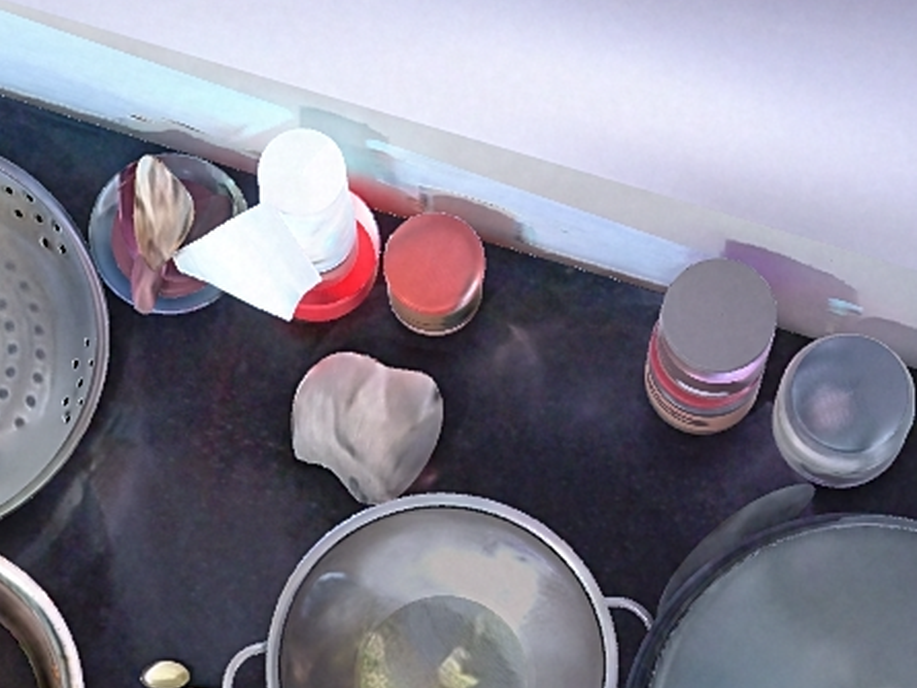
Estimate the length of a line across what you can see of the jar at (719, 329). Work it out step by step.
True span ≈ 7.8 cm
Edges: (661, 312), (770, 344)
Span in pixels = √((770 - 661)² + (344 - 312)²) = 114 px
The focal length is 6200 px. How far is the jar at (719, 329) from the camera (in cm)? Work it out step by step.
Depth = focal length · true span / span in pixels = 6200 · 7.8 / 114 = 424.2 cm
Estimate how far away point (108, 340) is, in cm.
451.2
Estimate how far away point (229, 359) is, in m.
4.550
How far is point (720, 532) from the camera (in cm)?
442.9
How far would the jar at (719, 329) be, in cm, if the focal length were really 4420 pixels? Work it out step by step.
Depth = focal length · true span / span in pixels = 4420 · 7.8 / 114 = 302.4 cm
